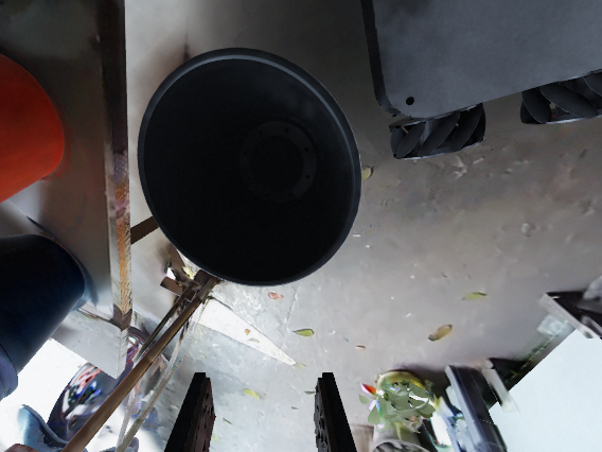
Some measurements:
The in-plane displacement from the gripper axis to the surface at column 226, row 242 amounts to 7.8 cm left and 7.8 cm down.
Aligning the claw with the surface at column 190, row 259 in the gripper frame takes 12.6 cm left and 8.5 cm down.
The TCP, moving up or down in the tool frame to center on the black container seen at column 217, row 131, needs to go 10.0 cm up.
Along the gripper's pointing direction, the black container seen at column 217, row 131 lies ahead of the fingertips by 37.4 cm.
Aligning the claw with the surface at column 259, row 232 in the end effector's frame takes 2.4 cm left and 7.5 cm down.
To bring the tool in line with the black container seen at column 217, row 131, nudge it left.
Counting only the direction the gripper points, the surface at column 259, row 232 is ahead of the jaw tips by 34.5 cm.
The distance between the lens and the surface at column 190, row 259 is 37.6 cm.
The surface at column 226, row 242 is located 33.0 cm from the end effector's fingertips.
